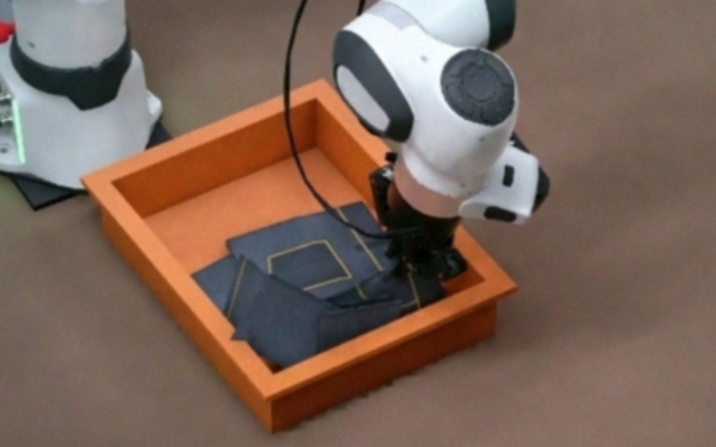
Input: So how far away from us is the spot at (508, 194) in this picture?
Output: 3.31 m.
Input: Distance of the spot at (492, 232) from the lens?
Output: 3.70 m.
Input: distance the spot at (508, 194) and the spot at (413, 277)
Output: 0.24 m.
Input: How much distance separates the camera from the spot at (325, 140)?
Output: 3.76 m.
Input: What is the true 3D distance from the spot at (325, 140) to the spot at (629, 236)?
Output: 0.33 m.
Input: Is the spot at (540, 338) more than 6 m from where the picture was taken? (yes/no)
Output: No.
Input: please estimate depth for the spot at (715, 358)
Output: 3.57 m.
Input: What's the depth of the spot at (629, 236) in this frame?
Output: 3.69 m.
